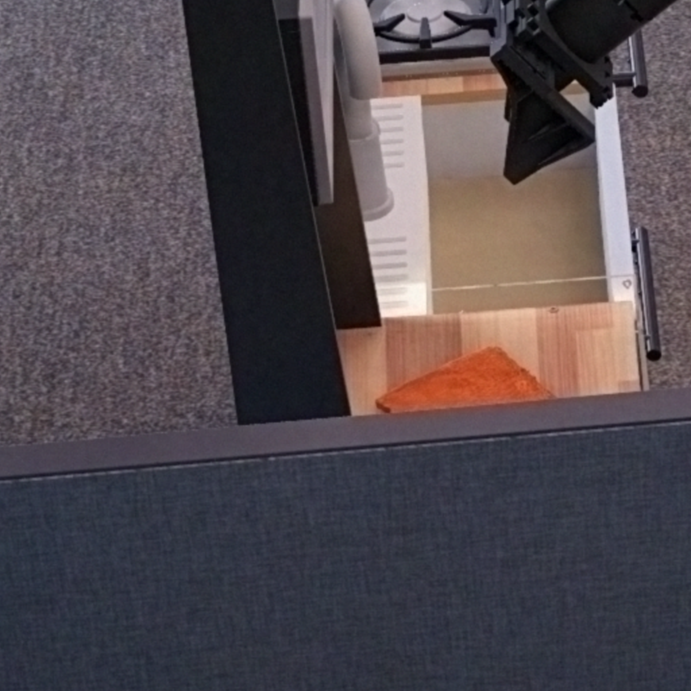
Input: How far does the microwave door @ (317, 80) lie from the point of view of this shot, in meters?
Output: The microwave door @ (317, 80) sits about 2.62 meters away.
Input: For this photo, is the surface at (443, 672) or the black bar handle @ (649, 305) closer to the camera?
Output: Looks like the surface at (443, 672).
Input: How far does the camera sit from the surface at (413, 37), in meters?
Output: Roughly 3.44 meters.
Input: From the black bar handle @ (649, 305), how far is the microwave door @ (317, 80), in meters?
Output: The distance is about 1.15 meters.
